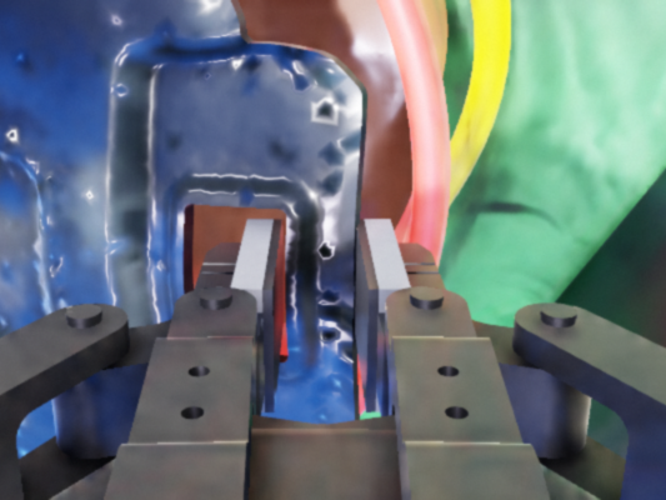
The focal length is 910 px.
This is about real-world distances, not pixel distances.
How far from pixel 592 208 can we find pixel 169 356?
1.044 ft

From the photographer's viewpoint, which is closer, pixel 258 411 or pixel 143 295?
pixel 258 411

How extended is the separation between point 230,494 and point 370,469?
0.022m

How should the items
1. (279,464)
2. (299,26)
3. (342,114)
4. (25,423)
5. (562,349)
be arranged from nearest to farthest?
(279,464), (562,349), (342,114), (25,423), (299,26)

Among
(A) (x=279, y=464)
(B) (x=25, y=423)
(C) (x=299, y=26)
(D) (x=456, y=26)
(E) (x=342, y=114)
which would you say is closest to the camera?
(A) (x=279, y=464)

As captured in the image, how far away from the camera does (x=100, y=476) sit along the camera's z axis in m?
0.095

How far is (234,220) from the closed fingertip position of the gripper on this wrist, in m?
0.149

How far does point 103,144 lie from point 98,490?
0.090 m

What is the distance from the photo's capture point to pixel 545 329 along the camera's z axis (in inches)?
4.97

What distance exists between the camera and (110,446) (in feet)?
0.423

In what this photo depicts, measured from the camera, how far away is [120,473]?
8.1 cm

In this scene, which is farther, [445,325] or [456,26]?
[456,26]

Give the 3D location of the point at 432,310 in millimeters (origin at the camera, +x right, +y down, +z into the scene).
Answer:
(14, 9, 132)

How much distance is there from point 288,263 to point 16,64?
2.50 inches

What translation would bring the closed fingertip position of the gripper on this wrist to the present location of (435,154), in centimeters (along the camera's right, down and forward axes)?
(2.5, -2.7, 3.0)

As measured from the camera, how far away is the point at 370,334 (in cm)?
14.4

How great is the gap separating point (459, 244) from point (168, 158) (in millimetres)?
265

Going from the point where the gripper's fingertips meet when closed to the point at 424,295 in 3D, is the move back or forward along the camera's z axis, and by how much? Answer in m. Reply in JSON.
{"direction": "back", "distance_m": 0.040}

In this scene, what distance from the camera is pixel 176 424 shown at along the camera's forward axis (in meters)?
0.093

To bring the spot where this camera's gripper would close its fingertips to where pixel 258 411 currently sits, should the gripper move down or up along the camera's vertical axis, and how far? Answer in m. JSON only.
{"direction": "down", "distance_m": 0.019}

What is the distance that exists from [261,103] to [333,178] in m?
0.019

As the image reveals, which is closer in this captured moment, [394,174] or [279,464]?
[279,464]

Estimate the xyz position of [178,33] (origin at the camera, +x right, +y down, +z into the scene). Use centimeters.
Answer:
(-2.8, -3.9, 16.1)

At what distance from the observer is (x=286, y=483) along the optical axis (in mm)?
94

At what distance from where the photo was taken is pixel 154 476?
8.1 cm

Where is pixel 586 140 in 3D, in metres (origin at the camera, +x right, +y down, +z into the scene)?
(0.107, -0.046, 0.385)

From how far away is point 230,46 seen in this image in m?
0.162
